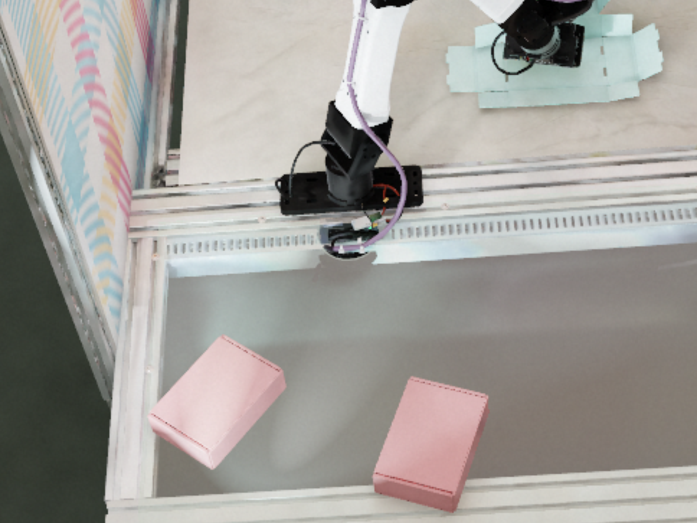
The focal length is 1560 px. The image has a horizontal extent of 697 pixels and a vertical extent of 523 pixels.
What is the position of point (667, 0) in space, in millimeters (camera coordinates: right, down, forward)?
(488, -398, 2391)

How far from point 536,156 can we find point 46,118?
0.76 m

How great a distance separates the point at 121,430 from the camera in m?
2.01

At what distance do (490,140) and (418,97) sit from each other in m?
0.14

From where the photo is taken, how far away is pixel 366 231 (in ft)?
7.16

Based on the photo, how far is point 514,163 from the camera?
221.6cm

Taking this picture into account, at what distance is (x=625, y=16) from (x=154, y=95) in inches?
28.72

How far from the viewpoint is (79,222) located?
74.73 inches

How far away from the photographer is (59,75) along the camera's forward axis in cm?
183.9

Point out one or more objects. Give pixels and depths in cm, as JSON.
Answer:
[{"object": "folded pink paper box", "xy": [205, 430], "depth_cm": 193.3}]

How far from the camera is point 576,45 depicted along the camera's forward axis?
2.25 metres

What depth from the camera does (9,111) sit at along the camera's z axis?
168.9cm

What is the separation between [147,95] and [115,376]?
0.55 metres

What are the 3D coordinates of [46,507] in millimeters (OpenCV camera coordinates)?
(-545, 445, 2813)

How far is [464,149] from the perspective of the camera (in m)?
2.24
